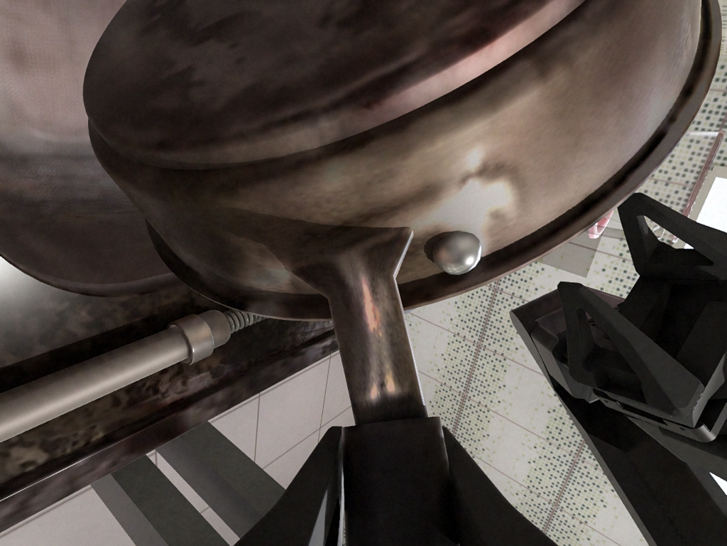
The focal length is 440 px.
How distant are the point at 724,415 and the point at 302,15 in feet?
0.880

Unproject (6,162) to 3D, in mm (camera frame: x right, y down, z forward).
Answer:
(-239, -74, 291)

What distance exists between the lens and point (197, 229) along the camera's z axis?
109 mm

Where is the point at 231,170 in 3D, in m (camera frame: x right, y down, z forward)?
(-0.028, -0.022, 0.093)

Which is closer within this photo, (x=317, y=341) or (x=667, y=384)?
(x=667, y=384)

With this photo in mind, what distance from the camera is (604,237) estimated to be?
1740 mm

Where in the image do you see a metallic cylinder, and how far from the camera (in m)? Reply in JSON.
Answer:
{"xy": [197, 336], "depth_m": 0.250}

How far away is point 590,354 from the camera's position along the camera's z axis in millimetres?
256

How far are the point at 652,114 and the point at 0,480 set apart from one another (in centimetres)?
30.7

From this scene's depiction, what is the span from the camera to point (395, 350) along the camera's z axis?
8.6 centimetres

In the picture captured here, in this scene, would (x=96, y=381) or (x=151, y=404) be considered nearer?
(x=96, y=381)

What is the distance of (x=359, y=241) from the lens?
9.7 centimetres

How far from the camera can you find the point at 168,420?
10.99 inches

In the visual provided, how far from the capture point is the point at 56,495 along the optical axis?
0.235m

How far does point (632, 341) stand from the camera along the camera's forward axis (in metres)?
0.214

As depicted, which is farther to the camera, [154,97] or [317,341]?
[317,341]

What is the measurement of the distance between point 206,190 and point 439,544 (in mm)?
82

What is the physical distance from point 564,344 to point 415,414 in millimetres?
446

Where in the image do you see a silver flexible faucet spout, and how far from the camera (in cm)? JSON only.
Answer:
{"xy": [36, 411], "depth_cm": 19.5}
